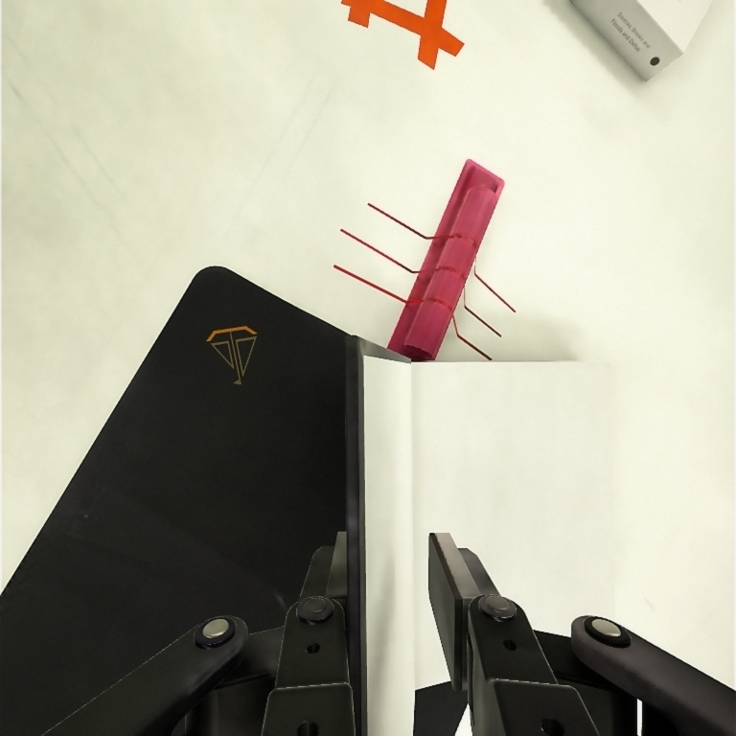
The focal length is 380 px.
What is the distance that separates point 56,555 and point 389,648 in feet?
0.87

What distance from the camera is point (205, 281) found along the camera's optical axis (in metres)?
0.29

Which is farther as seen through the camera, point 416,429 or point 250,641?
point 416,429

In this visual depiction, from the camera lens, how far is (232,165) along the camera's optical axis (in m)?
0.29

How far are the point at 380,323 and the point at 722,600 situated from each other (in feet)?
1.62

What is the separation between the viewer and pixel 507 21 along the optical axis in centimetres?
36.2

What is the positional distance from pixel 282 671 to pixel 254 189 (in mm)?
313

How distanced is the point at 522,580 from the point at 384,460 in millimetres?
257

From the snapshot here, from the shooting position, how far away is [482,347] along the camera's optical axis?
13.74 inches

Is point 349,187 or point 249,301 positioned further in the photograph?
point 349,187

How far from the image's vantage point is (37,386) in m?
0.26

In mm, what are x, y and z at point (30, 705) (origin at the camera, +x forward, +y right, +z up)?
(254, -226, -226)

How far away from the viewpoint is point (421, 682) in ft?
0.88

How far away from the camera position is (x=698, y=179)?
0.42 metres

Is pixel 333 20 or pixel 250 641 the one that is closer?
pixel 250 641

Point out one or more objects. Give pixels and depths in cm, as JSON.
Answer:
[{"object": "dark pink tube", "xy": [425, 334], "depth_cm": 30.4}]

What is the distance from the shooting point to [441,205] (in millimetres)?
341

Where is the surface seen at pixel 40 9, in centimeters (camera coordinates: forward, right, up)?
(26.4, -22.7, 24.9)
